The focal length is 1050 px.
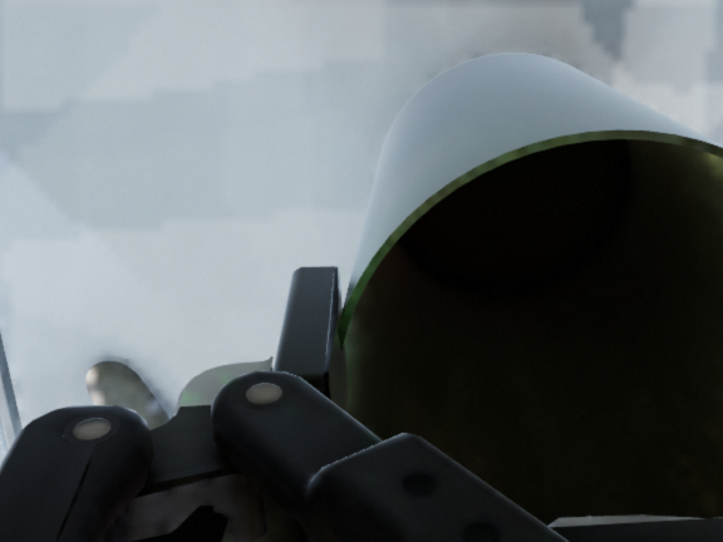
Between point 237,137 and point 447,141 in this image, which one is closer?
point 447,141

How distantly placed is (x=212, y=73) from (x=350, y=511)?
18.2 centimetres

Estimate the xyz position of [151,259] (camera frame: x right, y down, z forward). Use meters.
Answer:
(-0.056, -0.003, 0.281)

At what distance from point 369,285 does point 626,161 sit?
0.244 feet

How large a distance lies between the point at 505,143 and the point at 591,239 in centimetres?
11.0

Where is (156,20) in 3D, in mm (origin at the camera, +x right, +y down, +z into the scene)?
(-49, -60, 255)

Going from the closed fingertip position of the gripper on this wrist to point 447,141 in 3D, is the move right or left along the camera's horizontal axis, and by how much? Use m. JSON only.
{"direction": "left", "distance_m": 0.021}

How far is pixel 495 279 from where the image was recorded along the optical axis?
0.25 metres

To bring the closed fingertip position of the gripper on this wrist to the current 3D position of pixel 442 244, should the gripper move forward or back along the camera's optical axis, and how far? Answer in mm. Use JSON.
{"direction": "forward", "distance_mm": 69}

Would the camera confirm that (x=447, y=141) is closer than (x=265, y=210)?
Yes

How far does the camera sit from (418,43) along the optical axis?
9.97 inches

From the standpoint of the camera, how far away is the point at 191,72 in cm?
25.9

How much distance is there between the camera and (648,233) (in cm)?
22.3

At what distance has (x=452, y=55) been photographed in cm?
25.4

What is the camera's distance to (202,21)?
25.4cm

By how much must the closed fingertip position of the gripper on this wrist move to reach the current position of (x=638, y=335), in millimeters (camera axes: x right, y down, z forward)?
(23, 10, 37)

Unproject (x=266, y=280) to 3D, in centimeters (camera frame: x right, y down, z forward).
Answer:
(-2.5, 0.3, 28.1)

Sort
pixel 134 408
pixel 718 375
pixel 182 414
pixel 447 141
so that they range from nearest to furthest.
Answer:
pixel 182 414, pixel 447 141, pixel 718 375, pixel 134 408

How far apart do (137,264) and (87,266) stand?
0.045 ft

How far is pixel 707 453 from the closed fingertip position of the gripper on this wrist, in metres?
0.04

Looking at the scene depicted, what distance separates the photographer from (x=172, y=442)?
0.12 m

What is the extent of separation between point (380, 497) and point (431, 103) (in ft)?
0.39

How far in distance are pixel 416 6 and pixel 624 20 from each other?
0.05 metres

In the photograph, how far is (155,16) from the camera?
25.5 centimetres

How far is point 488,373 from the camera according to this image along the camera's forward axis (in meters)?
0.22

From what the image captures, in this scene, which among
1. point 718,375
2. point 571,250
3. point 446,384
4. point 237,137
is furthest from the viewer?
point 237,137

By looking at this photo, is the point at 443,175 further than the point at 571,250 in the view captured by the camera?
No
